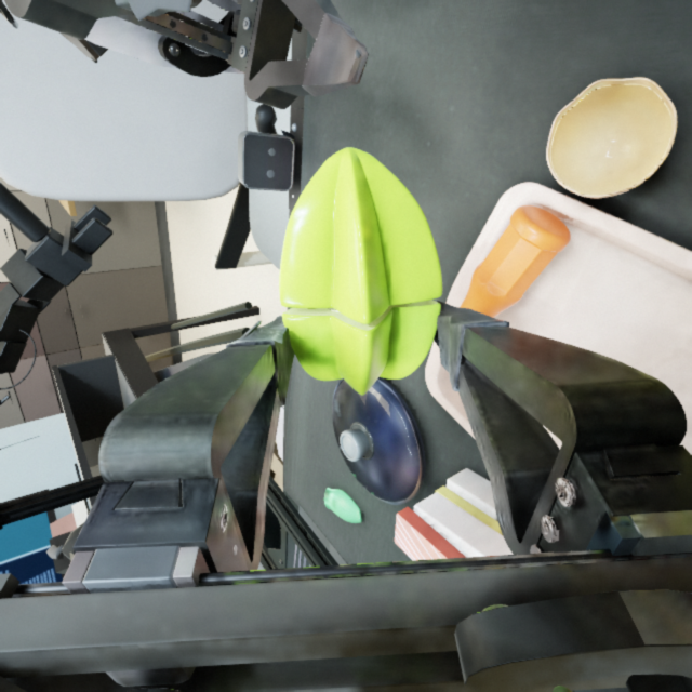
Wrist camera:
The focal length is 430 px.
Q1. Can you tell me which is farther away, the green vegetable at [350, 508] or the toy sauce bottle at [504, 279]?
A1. green vegetable

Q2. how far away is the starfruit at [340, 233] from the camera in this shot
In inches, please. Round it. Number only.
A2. 5

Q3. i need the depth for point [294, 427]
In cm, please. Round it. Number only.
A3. 52

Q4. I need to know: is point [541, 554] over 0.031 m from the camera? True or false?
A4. True.

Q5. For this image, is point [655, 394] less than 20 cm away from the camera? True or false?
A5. True.

